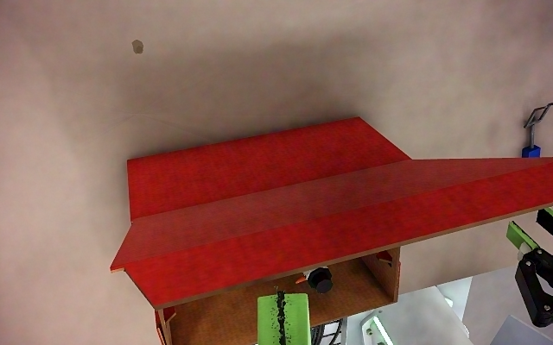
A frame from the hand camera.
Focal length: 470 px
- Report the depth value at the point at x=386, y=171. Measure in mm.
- Roughly 330 mm
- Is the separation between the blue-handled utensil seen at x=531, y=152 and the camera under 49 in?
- Yes
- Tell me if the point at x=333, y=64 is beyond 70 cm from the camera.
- No
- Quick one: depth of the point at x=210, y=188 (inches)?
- Roughly 14.4 in
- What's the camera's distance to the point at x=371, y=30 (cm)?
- Roughly 43.2 cm
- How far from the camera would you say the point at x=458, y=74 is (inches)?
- Roughly 19.1 in
